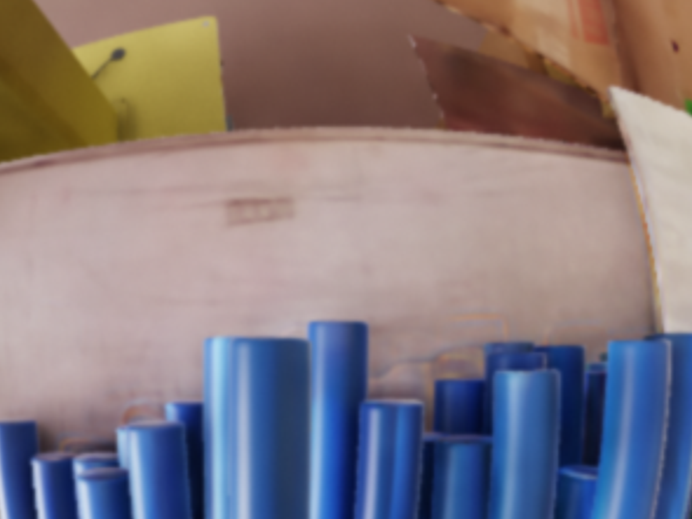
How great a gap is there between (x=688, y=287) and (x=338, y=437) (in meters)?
0.221

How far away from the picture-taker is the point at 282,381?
112mm

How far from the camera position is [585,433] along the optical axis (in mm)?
165

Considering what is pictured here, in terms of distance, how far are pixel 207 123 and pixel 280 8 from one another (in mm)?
604

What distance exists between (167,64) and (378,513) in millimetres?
789

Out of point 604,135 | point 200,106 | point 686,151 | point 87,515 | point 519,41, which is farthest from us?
point 200,106

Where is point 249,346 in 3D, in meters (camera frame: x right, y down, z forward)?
(-0.024, 0.022, 0.114)

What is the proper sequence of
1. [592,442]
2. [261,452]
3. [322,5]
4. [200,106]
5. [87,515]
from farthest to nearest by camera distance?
[322,5] > [200,106] > [592,442] > [87,515] > [261,452]

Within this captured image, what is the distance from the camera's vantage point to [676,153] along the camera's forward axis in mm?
238

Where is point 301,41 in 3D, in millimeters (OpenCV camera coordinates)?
(-93, -555, 1077)

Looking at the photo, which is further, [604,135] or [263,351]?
[604,135]

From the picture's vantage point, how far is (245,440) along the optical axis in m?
0.109

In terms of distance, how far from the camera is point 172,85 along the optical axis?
70.9cm

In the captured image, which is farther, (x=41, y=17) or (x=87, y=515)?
(x=41, y=17)

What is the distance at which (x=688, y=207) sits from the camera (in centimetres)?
23.1

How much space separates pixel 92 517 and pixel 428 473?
5.05 inches

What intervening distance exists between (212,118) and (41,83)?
1.028 ft

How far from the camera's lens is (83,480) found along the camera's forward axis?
135 millimetres

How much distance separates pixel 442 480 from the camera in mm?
144

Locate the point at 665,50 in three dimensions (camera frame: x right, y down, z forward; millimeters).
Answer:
(374, -245, 408)

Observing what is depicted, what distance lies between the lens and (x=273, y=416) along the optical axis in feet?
0.359

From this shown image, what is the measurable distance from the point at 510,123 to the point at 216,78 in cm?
48.1

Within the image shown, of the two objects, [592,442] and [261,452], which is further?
[592,442]
